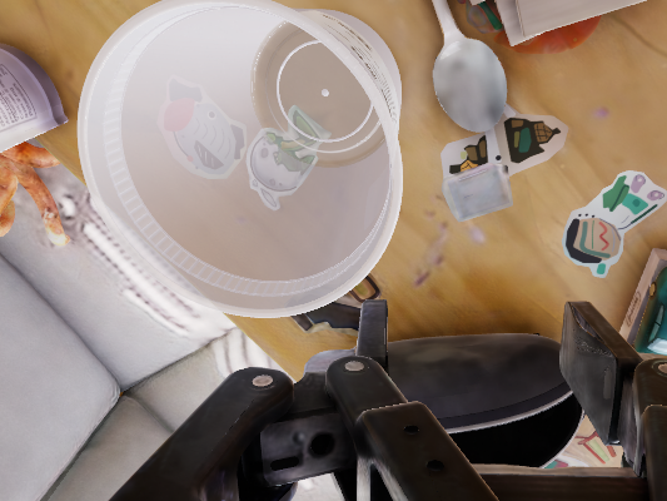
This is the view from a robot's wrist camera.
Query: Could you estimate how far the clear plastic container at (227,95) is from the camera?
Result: 30.4 centimetres
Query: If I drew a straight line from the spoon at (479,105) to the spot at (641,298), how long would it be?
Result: 14.6 centimetres
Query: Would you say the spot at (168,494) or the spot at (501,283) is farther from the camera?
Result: the spot at (501,283)
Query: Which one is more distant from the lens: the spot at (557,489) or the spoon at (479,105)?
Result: the spoon at (479,105)
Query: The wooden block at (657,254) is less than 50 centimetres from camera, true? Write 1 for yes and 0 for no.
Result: 1
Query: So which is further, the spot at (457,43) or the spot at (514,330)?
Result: the spot at (514,330)
